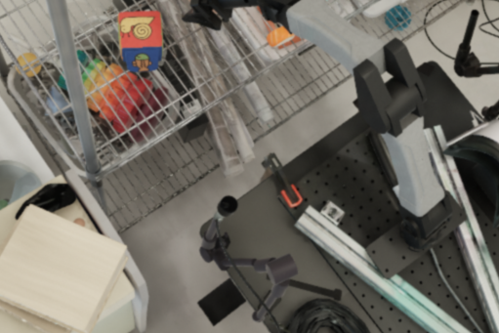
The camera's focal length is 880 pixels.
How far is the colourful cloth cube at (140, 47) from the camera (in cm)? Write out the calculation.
Actual size ≈ 12.1 cm
Opposite edges: (140, 10), (140, 72)
Size in pixels = 72 - 10 = 62 px
Distance from the camera = focal length * actual size / size in pixels = 880 * 12.1 / 62 = 171.7 cm
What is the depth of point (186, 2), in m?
2.394
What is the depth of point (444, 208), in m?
1.511
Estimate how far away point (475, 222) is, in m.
1.669
